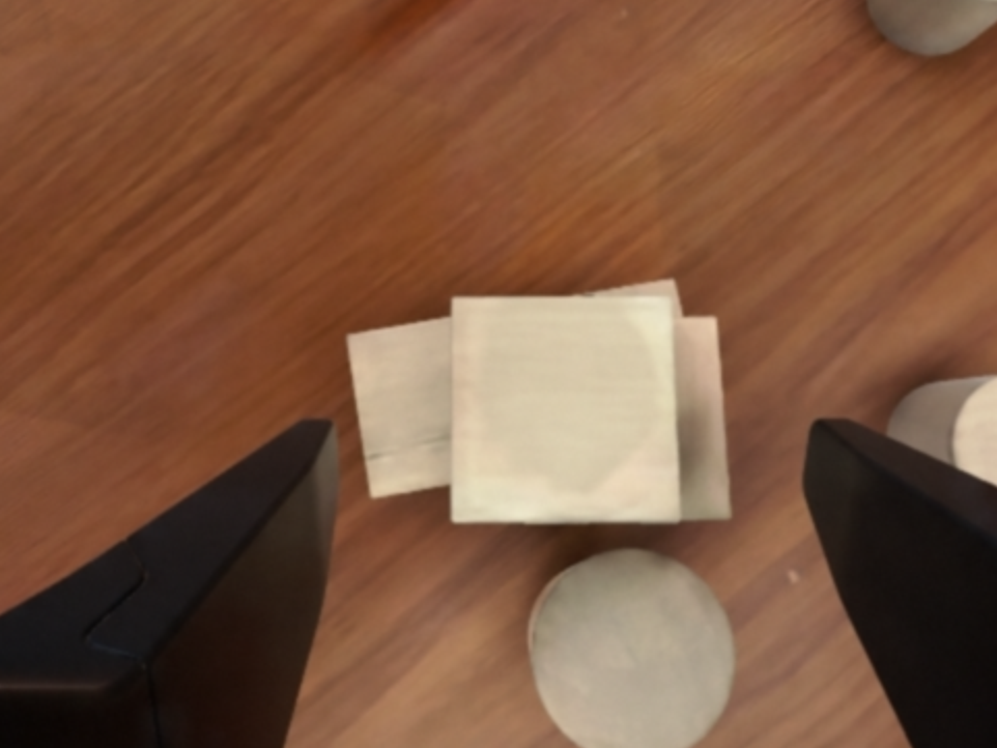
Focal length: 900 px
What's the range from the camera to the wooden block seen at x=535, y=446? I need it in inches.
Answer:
4.5 in from the camera.
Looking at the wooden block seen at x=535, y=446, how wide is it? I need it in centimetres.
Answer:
About 2.9 cm.
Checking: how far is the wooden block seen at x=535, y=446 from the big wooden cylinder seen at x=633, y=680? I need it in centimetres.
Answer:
I'd say 4.7 cm.
